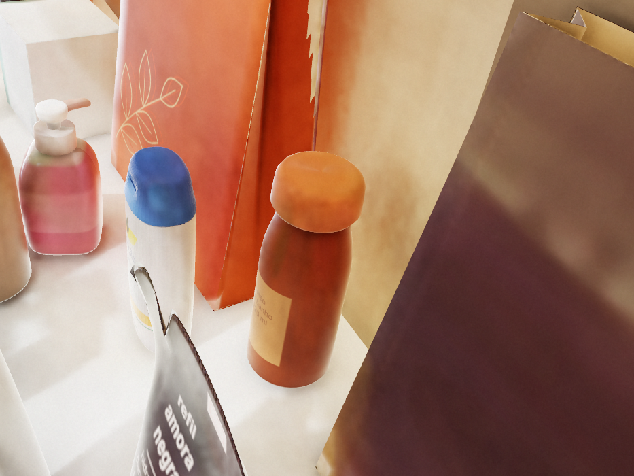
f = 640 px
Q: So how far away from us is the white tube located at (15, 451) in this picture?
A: 265 millimeters
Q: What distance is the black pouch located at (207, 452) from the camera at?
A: 237 millimeters
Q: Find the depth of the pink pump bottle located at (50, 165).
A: 450 millimeters
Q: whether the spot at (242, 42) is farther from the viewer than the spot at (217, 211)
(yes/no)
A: No
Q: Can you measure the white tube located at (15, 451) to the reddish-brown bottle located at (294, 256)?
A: 167 millimeters
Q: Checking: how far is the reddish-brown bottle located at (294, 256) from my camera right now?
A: 361 millimeters
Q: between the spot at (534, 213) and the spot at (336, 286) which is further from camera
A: The spot at (336, 286)
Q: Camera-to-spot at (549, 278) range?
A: 237 millimeters
